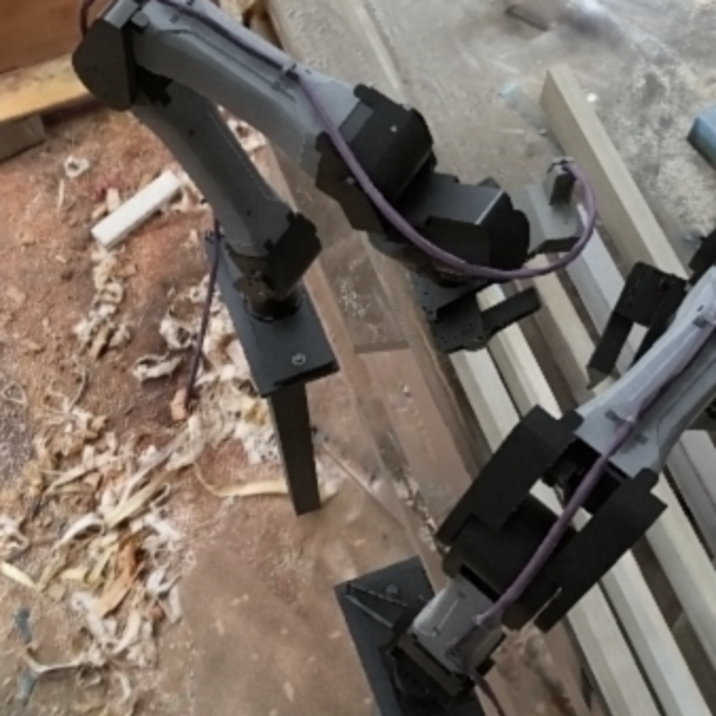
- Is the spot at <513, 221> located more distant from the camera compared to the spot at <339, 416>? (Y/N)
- N.
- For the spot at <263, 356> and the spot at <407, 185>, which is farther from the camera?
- The spot at <263, 356>.
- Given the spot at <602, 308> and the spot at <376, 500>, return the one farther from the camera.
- The spot at <376, 500>.
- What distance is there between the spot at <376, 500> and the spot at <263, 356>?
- 33.1 inches.
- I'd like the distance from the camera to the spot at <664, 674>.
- 34.2 inches.
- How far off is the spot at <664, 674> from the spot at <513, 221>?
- 18.0 inches.
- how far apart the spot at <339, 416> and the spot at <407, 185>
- 45.4 inches.
